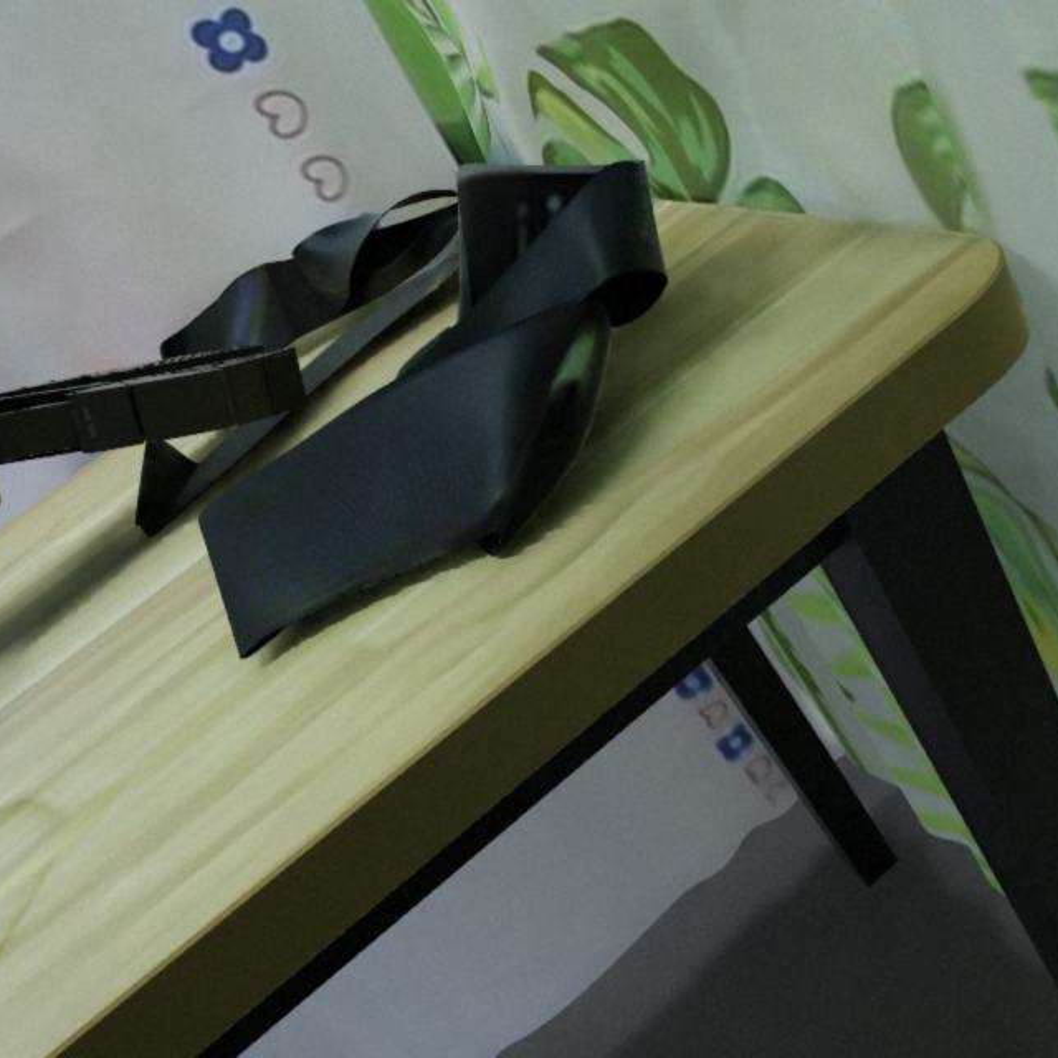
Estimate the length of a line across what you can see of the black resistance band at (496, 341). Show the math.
Actual size ≈ 17.6 cm
Endpoints: (282, 631), (632, 160)
Size in the image = √((632 − 282)² + (631 − 160)²) = 587 px
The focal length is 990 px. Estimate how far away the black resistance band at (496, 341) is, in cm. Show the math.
Distance from the camera = focal length × actual size / size in the image = 990 × 17.6 / 587 = 29.7 cm
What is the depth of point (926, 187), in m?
0.269
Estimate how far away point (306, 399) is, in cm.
46.2
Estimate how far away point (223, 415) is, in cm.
41.8
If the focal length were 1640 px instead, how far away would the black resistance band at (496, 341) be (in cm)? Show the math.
Distance from the camera = focal length × actual size / size in the image = 1640 × 17.6 / 587 = 49.2 cm
